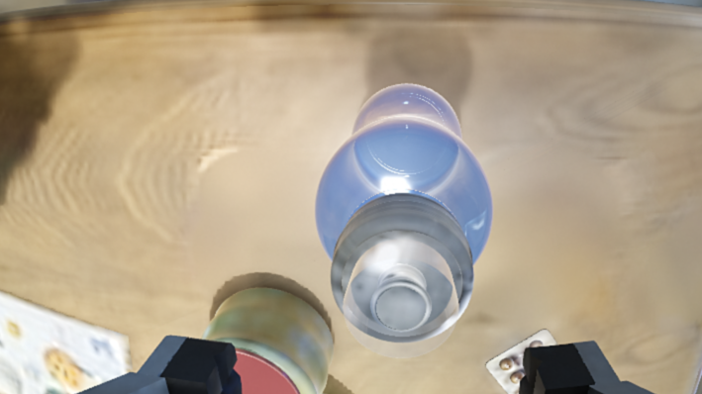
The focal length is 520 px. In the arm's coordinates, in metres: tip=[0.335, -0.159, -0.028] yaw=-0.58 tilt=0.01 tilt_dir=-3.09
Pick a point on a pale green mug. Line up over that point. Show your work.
Pale green mug: pixel (310, 356)
Where the gripper would land: (382, 322)
Gap right in the image ≈ -0.064 m
Gap up in the image ≈ -0.147 m
Image right, in the arm's axes = (cos(yaw), sin(yaw)) = (cos(-0.58), sin(-0.58)) = (0.836, -0.548)
Image up, in the arm's axes = (-sin(yaw), cos(yaw)) = (0.548, 0.836)
Move = gap right · image right + gap up · image up = -0.064 · (0.836, -0.548) + (-0.147) · (0.548, 0.836) = (-0.134, -0.088) m
New position = tip + move = (0.335, -0.159) + (-0.134, -0.088) = (0.201, -0.247) m
Length of the move = √((-0.134)² + (-0.088)²) = 0.160 m
Lined up already (within 0.02 m)? 0.160 ≥ 0.02, so no
